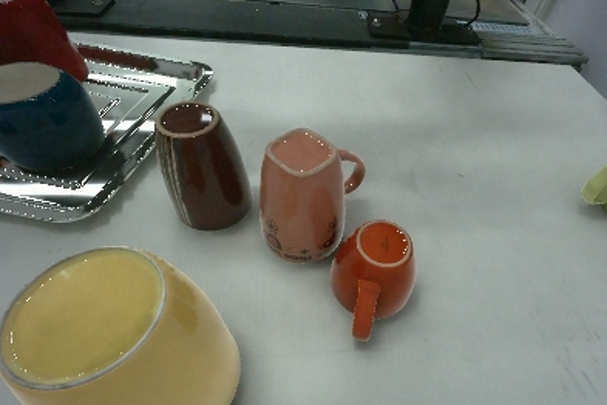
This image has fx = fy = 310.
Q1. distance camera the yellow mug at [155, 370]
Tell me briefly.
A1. Its depth is about 11.9 centimetres.

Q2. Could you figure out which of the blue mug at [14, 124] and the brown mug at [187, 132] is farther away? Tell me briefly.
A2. The blue mug.

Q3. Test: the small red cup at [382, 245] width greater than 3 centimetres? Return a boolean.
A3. True

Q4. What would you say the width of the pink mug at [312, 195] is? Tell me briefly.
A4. About 6.6 centimetres.

